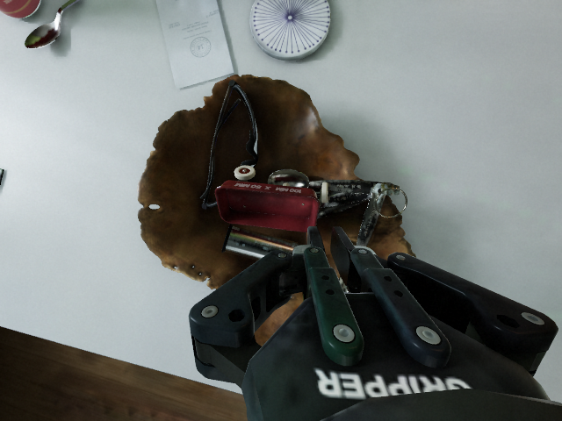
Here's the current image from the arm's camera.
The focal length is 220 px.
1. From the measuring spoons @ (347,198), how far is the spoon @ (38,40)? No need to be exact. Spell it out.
forty-seven centimetres
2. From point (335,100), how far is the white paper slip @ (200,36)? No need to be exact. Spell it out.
twenty centimetres
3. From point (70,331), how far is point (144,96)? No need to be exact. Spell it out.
thirty-three centimetres
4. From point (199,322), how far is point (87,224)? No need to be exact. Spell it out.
thirty-two centimetres
